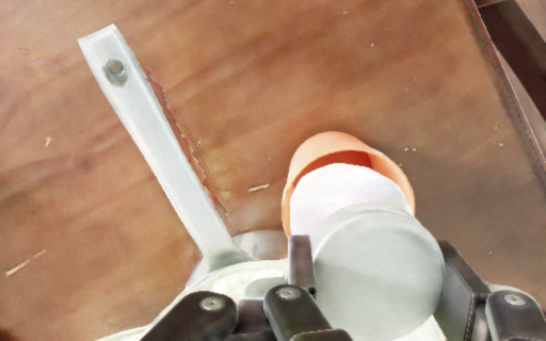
Work out how far left or right the steel pot at [127, 86] is from the claw. Measure in inches. No need to be exact.

Left 4 in.

How much reach is still needed along the approach axis to get level with the steel pot at [127, 86] (inches)? No need to be exact.

Approx. 4 in.

